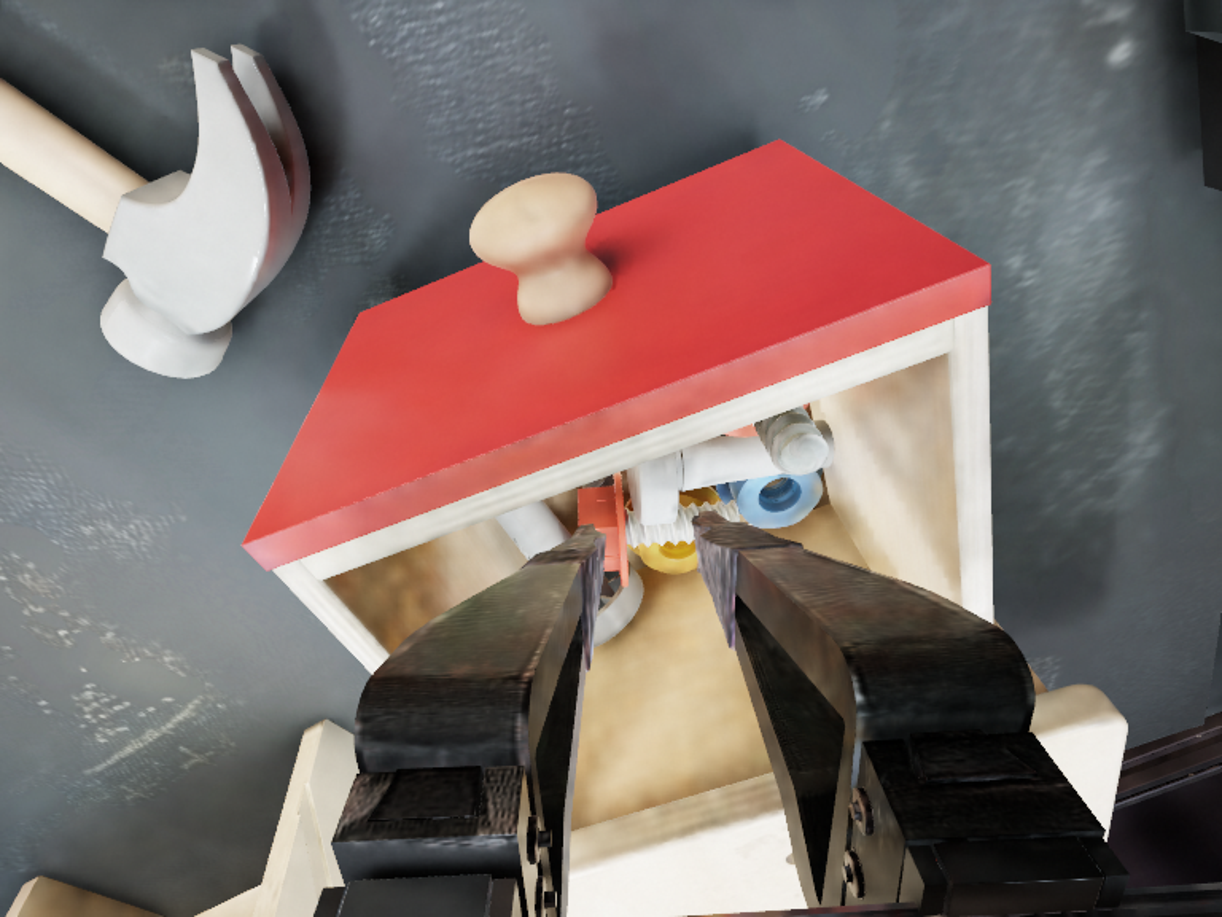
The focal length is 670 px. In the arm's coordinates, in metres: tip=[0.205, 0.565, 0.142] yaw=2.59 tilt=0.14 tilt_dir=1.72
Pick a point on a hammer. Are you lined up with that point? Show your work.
Hammer: at (206, 225)
Spot straight below the gripper: (624, 428)
Gap right in the picture: about -0.085 m
Gap up in the picture: about 0.068 m
Picture right, in the arm's axes = (cos(yaw), sin(yaw)) = (cos(2.59), sin(2.59)) = (-0.852, 0.524)
Picture up, in the arm's axes = (-sin(yaw), cos(yaw)) = (-0.524, -0.852)
Move = gap right * picture right + gap up * picture up = -0.085 * (-0.852, 0.524) + 0.068 * (-0.524, -0.852) = (0.037, -0.102) m
New position = tip + move = (0.205, 0.565) + (0.037, -0.102) = (0.242, 0.463) m
Distance to move = sqrt(0.037^2 + (-0.102)^2) = 0.109 m
Lined up (within 0.02 m)? 0.109 >= 0.02, so no
